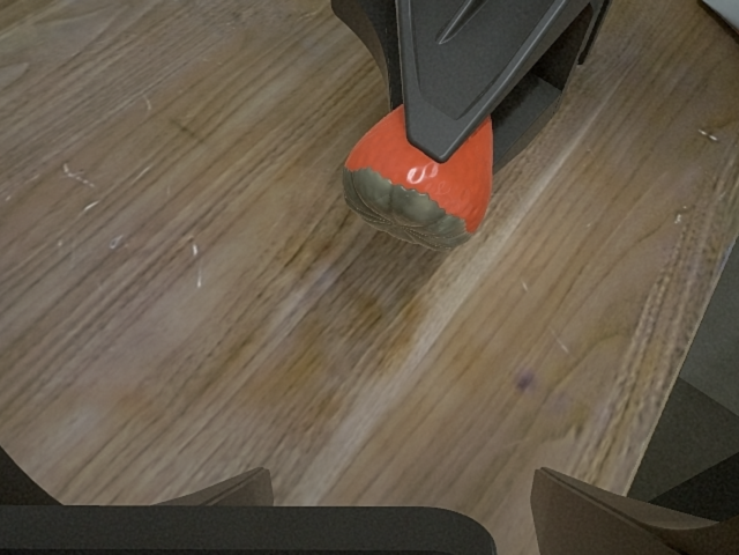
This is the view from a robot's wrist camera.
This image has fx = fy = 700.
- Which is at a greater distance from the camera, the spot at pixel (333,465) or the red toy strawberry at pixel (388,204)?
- The spot at pixel (333,465)
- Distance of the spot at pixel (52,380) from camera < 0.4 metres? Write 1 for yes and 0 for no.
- 1
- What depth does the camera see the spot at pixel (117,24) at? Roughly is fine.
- Approx. 0.40 metres
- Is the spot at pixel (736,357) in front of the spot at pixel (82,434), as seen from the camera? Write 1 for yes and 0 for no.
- 0
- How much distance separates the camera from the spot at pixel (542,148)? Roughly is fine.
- Approx. 0.41 metres
